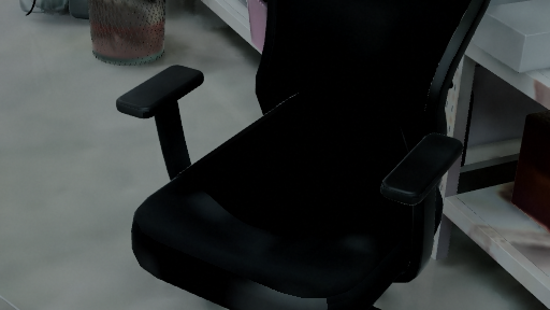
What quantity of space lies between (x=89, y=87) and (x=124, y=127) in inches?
12.37

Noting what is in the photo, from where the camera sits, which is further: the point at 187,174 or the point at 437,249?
the point at 437,249

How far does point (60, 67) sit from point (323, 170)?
180.5 centimetres

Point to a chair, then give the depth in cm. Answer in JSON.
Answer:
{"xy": [329, 140], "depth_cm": 200.6}

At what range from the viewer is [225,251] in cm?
181.0

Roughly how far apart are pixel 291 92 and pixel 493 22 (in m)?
0.454

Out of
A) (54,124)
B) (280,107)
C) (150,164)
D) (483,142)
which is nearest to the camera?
(280,107)

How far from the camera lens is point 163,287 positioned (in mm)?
2429

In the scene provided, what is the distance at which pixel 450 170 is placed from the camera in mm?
2452

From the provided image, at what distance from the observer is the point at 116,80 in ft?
11.276

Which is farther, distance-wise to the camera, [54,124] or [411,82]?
[54,124]

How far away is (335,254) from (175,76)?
1.650 feet

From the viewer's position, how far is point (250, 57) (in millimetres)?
3649

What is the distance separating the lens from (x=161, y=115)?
2007mm

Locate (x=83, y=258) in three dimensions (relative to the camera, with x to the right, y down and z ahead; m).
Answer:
(-0.477, 0.258, 2.520)

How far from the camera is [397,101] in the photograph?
2.012m

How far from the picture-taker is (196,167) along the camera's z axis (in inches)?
80.20

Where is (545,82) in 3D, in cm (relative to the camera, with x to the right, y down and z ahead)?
(55.4, -14.9, 207.4)
